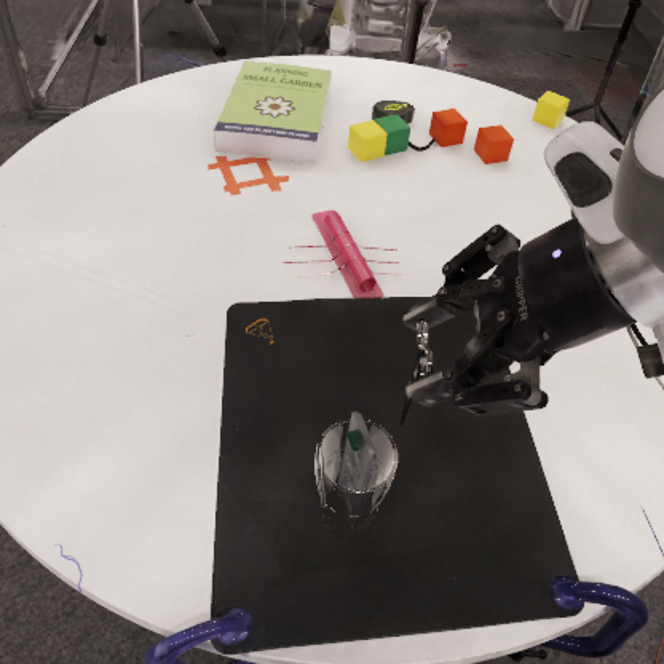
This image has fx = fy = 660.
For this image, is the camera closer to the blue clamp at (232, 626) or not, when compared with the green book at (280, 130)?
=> Yes
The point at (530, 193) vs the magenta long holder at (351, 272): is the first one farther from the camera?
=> Yes
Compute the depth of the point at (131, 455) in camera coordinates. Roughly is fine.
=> ~0.77 meters
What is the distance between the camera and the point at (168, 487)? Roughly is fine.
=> ~0.75 meters
